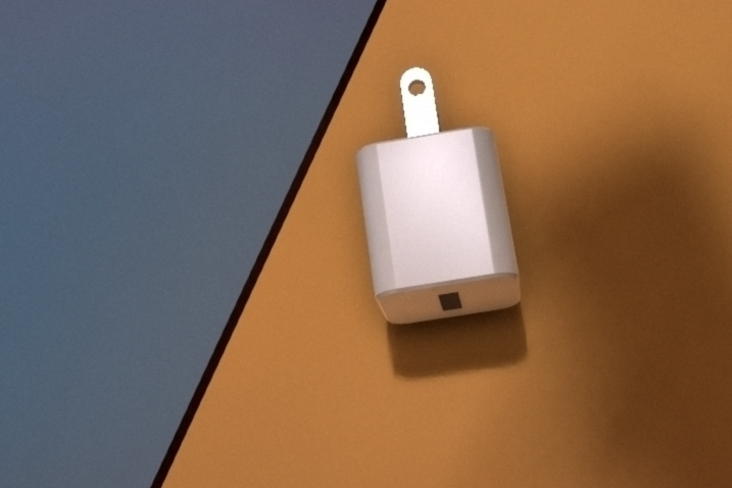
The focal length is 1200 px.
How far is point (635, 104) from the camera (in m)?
0.241
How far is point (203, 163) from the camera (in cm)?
25.0
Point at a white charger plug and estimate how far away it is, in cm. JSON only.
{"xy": [426, 194], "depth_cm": 21.3}
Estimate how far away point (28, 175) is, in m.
0.255
